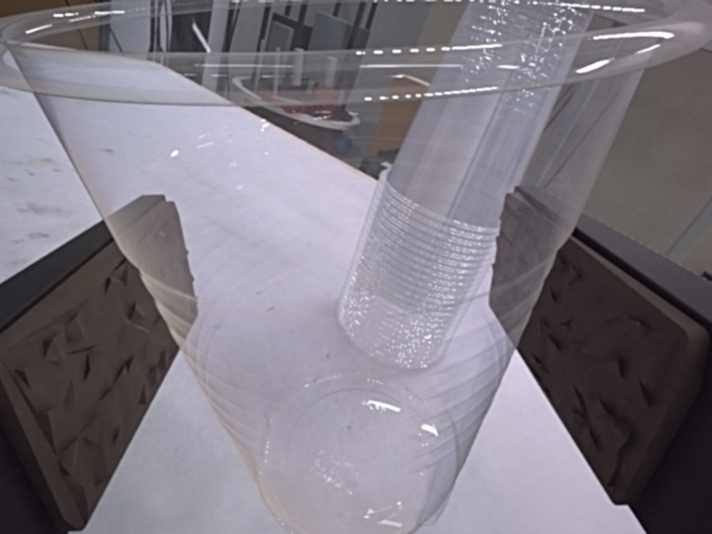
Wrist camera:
How far off is the point at column 477, row 452 from whoever took this picture? Use a full sentence.

The z-distance from the camera to the point at column 477, row 452 is 7.7 inches.

Find the depth of the point at column 477, row 486. Use a full sentence.

The point at column 477, row 486 lies at roughly 7.1 inches from the camera.

What's the distance to the point at column 436, row 524 from the camera position? Use a full sentence.

Measured from the camera, the point at column 436, row 524 is 6.2 inches away.

Find the distance between the point at column 477, row 486 and the point at column 698, row 464. Use a full sentence.

The point at column 477, row 486 and the point at column 698, row 464 sit about 6.3 inches from each other.

Looking at this photo, what's the depth of the point at column 698, row 464? Use a full sentence.

Relative to the camera, the point at column 698, row 464 sits at a depth of 1.5 inches.

In terms of depth, which comes first from the camera: the point at column 17, row 346 or the point at column 249, row 506? Use a full sentence.

Out of the point at column 17, row 346 and the point at column 249, row 506, closest to the camera is the point at column 17, row 346.

is the point at column 436, row 531 closer than 3 inches to the camera

No.

